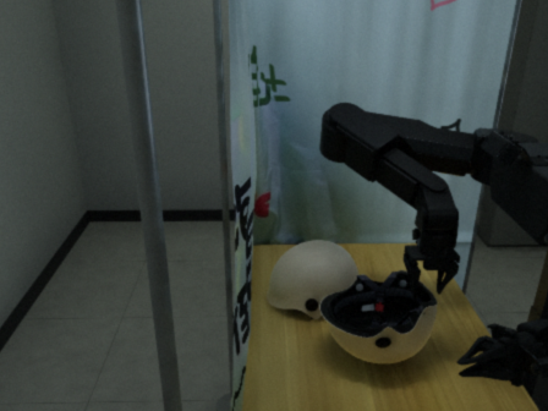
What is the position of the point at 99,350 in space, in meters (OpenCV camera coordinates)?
(-0.788, 0.658, 2.399)

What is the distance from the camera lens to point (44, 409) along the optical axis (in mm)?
2052

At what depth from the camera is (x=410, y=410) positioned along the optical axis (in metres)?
1.038

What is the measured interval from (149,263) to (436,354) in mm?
859

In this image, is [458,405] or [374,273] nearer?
[458,405]

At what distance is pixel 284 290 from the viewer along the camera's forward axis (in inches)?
52.91

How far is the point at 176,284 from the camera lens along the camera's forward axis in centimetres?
294.8

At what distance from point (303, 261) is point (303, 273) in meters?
0.034

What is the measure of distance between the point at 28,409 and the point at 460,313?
1.676 metres

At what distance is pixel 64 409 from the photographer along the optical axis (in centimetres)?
205.2

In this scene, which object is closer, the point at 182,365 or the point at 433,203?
the point at 433,203

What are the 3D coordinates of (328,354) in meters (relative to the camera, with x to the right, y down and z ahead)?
(0.125, 0.341, 1.206)

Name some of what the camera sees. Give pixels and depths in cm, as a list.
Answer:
- cream helmet (368, 334): 108.1 cm

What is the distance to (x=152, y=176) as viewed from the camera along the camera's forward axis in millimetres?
534

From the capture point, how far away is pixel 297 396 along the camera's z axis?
1.075 meters

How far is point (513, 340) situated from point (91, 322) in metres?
2.172

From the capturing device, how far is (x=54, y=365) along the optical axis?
7.554ft
